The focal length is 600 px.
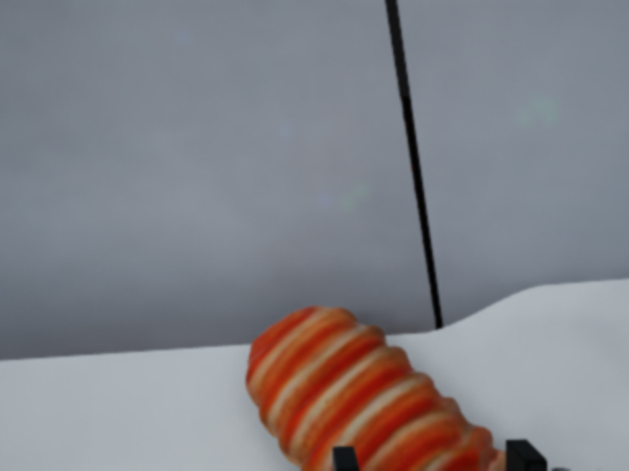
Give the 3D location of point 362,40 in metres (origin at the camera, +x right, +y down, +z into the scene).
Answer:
(0.018, -0.075, 0.228)

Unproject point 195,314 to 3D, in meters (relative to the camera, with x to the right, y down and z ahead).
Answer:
(-0.070, 0.047, 0.353)

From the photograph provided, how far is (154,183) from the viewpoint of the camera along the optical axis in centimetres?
28.8

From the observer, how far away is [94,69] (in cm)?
24.9

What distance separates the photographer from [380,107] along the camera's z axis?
9.69 inches

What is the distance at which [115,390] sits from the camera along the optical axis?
31.6 cm

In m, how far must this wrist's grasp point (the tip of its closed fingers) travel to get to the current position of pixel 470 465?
0.027

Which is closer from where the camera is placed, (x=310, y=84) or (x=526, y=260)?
(x=310, y=84)

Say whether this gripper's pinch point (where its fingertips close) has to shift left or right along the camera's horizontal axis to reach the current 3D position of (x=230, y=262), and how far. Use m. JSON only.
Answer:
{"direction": "left", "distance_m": 0.082}

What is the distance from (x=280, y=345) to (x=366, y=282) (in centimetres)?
7.1

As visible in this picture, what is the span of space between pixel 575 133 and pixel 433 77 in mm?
65

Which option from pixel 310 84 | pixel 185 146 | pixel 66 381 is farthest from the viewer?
pixel 66 381

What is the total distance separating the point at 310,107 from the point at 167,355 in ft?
0.528

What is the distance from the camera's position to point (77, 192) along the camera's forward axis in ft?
0.973

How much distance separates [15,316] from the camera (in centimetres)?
37.2

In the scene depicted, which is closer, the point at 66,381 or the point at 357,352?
the point at 357,352

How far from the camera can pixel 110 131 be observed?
27.0 cm

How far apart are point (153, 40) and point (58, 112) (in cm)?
6.1

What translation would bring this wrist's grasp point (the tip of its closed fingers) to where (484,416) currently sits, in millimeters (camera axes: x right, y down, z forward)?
(36, 3, 66)

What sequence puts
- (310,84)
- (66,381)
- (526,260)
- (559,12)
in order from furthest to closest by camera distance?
1. (66,381)
2. (526,260)
3. (310,84)
4. (559,12)

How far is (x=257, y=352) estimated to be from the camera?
0.275 m

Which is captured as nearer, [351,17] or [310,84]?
[351,17]

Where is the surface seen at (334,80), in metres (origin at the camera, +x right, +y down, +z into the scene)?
(0.008, -0.062, 0.240)

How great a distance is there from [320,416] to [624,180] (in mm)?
166

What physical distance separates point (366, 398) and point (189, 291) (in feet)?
0.460

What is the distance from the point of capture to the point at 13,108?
267mm
